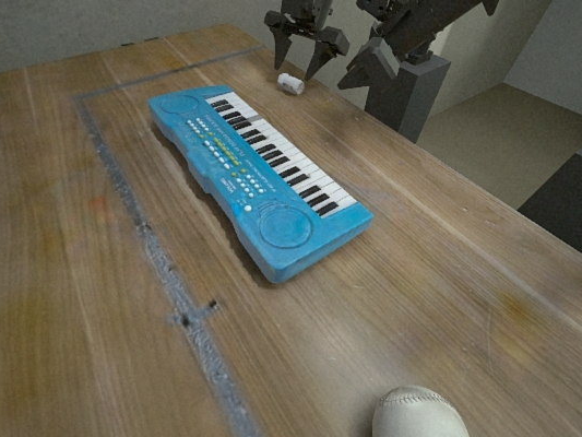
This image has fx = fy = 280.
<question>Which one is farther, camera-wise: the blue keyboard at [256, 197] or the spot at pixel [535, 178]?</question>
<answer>The spot at pixel [535, 178].</answer>
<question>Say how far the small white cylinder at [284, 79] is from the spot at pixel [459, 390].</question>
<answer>Just about 611 millimeters.</answer>
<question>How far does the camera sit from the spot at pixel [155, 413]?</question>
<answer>Depth: 264 millimeters.</answer>
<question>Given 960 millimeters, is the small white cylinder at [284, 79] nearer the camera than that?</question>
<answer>Yep.</answer>
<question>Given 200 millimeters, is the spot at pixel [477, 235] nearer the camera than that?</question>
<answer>Nope.</answer>
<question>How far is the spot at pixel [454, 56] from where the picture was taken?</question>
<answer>1756 millimeters from the camera.</answer>
